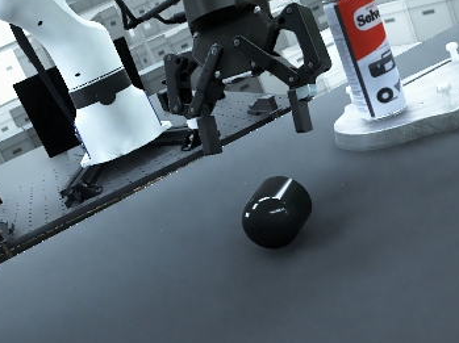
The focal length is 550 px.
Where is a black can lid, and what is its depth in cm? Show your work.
Location: (284, 221)
Edges: (255, 244), (297, 181)
Apparent span = √((297 - 255)² + (244 - 181)²) = 76 px
Actual span ≈ 6.6 cm
Distance = focal length · actual span / apparent span = 550 · 6.6 / 76 = 47.8 cm
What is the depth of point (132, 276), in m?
0.557
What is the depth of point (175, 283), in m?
0.501
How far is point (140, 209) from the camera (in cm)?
75.9
